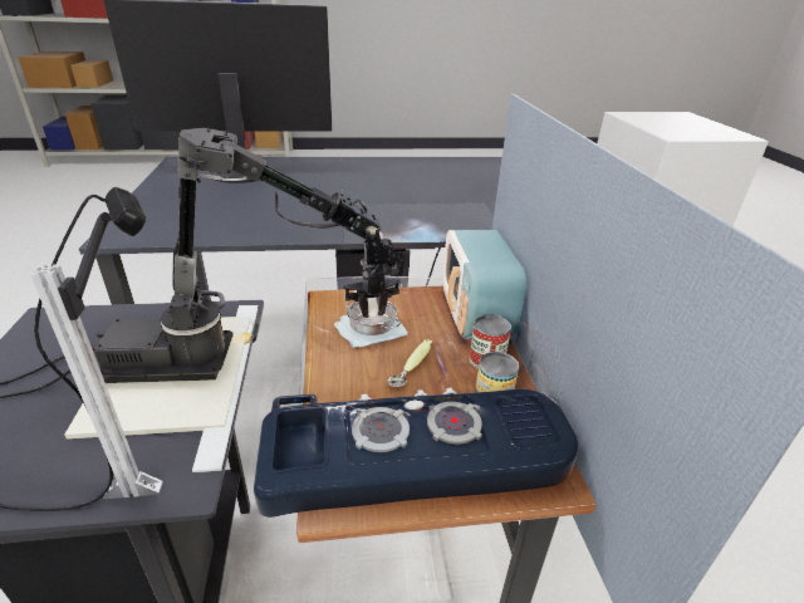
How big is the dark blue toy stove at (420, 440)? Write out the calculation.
True size ~ 45.1 cm
Opposite edges: (257, 458), (570, 425)
Apparent size = sqrt((570 - 257)**2 + (458 - 425)**2) = 315 px
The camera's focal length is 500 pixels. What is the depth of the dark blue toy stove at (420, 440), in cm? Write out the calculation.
Distance = focal length * true size / apparent size = 500 * 45.1 / 315 = 71.6 cm
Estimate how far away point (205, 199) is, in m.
1.436
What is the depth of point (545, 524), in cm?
76.8
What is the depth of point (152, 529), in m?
0.699
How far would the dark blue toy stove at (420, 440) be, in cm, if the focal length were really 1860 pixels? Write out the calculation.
Distance = focal length * true size / apparent size = 1860 * 45.1 / 315 = 266.3 cm
